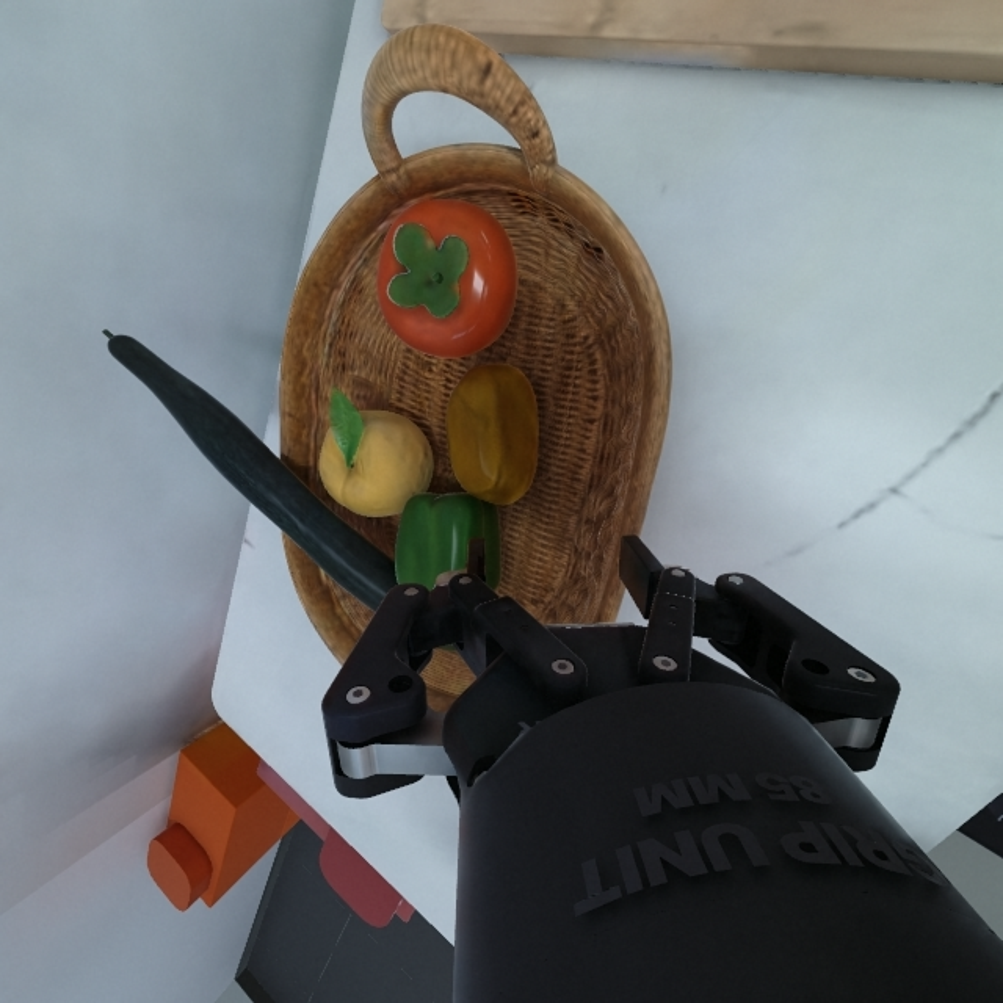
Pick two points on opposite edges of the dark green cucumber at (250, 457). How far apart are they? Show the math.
Actual size ≈ 3.5 cm
Opposite edges: (229, 482), (264, 443)
Size in pixels = sqrt((264 - 229)^2 + (482 - 443)^2) = 52 px
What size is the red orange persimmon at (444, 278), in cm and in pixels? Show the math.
Actual size ≈ 8.5 cm
Opposite edges: (376, 278), (516, 278)
Size in pixels = 516 - 376 = 140 px
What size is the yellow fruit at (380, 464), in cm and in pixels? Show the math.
Actual size ≈ 8.0 cm
Opposite edges: (324, 440), (429, 486)
Size in pixels = sqrt((429 - 324)^2 + (486 - 440)^2) = 115 px
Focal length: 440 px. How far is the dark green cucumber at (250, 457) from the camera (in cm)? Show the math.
Depth = focal length * actual size / size in pixels = 440 * 3.5 / 52 = 29.6 cm
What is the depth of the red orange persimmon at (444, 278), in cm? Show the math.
Depth = focal length * actual size / size in pixels = 440 * 8.5 / 140 = 26.7 cm
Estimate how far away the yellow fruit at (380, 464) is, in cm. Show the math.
Depth = focal length * actual size / size in pixels = 440 * 8.0 / 115 = 30.6 cm
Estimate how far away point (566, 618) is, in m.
0.31
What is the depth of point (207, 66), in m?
0.38
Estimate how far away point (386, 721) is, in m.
0.10
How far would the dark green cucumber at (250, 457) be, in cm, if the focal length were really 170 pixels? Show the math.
Depth = focal length * actual size / size in pixels = 170 * 3.5 / 52 = 11.4 cm
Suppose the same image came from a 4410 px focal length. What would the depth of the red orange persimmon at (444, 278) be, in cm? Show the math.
Depth = focal length * actual size / size in pixels = 4410 * 8.5 / 140 = 267.8 cm
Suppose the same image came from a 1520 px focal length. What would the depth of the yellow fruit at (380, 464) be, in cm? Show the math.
Depth = focal length * actual size / size in pixels = 1520 * 8.0 / 115 = 105.7 cm
